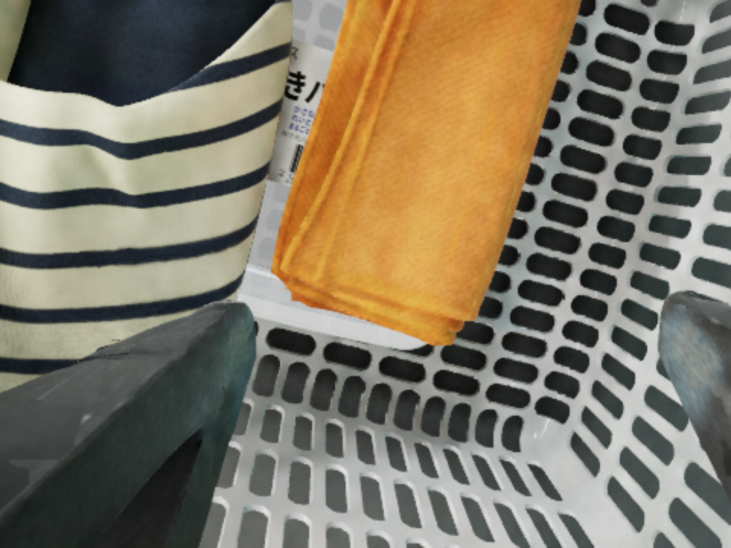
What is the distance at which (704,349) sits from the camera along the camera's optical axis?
0.336 ft

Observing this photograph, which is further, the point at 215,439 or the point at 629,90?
the point at 629,90

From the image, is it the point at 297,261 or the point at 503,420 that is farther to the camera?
the point at 503,420

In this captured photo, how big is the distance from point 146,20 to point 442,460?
0.747 ft

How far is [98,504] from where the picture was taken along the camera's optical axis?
6.8 cm

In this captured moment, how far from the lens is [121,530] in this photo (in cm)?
8.9

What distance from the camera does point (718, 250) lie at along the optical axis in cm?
29.4

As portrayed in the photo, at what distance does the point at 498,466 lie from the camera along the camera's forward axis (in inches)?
13.85

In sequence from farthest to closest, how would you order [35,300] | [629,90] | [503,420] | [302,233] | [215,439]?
1. [503,420]
2. [629,90]
3. [302,233]
4. [35,300]
5. [215,439]

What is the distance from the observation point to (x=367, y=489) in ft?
1.288

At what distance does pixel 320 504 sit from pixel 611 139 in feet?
0.765

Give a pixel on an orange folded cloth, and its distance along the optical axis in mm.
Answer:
[358, 238], 257 mm

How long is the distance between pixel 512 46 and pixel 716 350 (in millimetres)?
171

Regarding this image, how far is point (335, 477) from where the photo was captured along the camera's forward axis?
1.280ft

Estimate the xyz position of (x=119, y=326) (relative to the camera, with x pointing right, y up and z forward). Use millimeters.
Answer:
(-81, -17, 244)

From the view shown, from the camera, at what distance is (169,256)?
242 millimetres

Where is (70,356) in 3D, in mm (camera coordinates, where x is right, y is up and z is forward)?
(-97, -27, 244)

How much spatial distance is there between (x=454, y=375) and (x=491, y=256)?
14.2cm

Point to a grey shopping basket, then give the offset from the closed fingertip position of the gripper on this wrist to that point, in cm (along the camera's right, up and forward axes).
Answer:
[535,440], offset (7.3, -7.9, 26.4)
